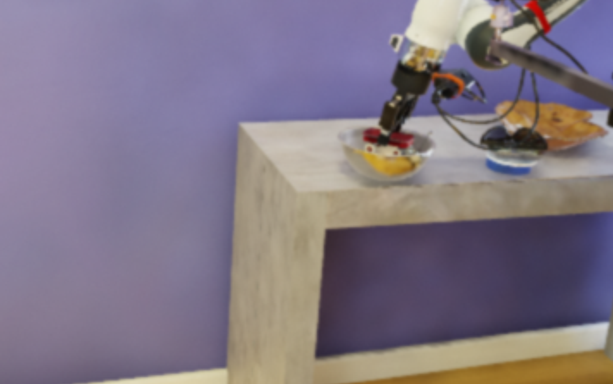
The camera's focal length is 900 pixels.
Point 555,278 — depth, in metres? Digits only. 2.71
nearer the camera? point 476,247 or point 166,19 point 166,19
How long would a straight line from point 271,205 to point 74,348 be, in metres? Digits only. 0.69
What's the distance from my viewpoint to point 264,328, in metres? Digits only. 2.06
